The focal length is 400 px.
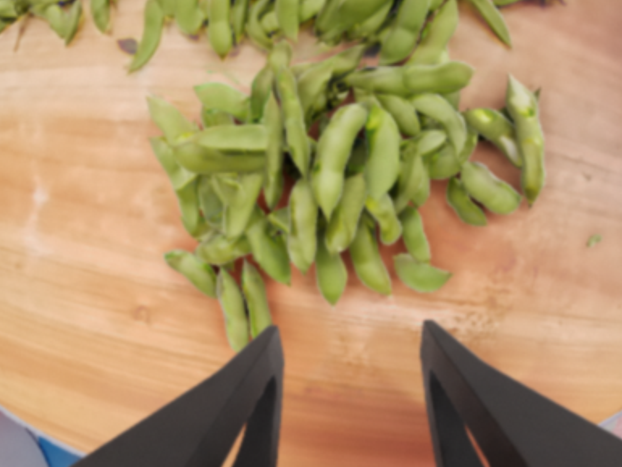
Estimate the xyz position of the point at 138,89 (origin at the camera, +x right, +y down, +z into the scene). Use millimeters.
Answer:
(-91, -74, 187)

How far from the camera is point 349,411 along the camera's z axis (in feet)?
0.63

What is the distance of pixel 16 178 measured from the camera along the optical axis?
0.20 meters

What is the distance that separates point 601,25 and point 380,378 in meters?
0.23

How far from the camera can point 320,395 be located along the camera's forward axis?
19.4 centimetres

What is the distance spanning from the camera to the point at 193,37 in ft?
0.60

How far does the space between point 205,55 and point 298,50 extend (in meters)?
0.05

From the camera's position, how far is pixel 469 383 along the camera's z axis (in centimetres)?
6.7

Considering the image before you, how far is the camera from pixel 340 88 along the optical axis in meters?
0.17

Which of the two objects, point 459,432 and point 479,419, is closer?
point 479,419

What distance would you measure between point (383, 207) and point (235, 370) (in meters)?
0.10

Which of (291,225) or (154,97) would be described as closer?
(291,225)

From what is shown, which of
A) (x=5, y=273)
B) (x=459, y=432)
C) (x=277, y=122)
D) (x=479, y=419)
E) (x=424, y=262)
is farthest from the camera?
(x=5, y=273)

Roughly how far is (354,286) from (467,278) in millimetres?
55

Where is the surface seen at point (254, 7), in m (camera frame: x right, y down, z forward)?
(-0.030, -0.107, 0.169)

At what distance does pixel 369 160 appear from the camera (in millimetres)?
158

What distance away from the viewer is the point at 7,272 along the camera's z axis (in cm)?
20.4
